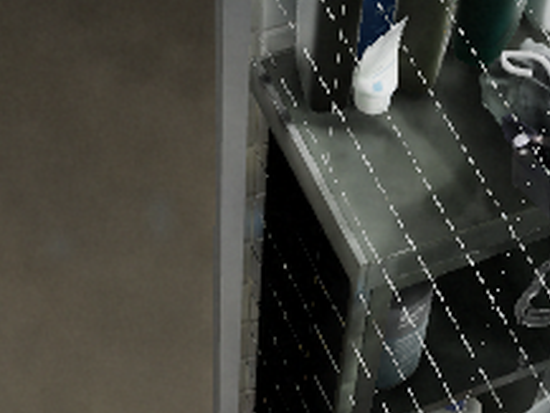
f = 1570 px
How far away from the viewer does pixel (x=153, y=140) sit, in feet? Answer in JSON.
Answer:
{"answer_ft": 8.0}
Checking: how far is pixel (x=188, y=84) from my camera right now, in feet? Answer in JSON.
Answer:
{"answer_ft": 8.2}
what depth is pixel (x=525, y=388) at
Report lengths in feet. Answer in JSON.
Answer:
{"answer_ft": 5.0}
